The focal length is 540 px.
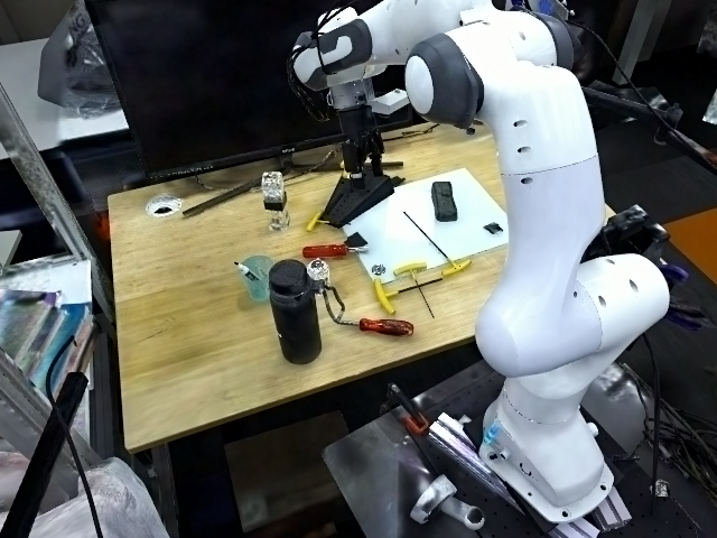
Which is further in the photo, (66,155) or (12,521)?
(66,155)

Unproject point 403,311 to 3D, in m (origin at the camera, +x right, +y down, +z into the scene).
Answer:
(0.099, 0.091, 1.182)

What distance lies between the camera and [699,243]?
232.6 cm

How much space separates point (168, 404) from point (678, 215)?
2.346 m

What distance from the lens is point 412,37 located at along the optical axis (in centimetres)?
73.1

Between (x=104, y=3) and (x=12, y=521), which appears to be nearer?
(x=12, y=521)

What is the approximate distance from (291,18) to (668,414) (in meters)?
1.161

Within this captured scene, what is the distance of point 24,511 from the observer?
1.817ft

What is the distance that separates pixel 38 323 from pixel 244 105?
682mm

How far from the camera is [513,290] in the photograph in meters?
0.639

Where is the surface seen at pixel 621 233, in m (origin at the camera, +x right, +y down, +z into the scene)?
(0.552, -0.074, 1.138)

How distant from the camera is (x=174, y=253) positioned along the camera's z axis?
1.321 meters

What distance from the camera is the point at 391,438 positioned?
100.8cm

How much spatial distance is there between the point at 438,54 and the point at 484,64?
0.176ft

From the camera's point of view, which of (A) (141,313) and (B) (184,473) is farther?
(B) (184,473)

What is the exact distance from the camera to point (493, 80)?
2.023 feet

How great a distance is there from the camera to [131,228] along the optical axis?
1388 mm
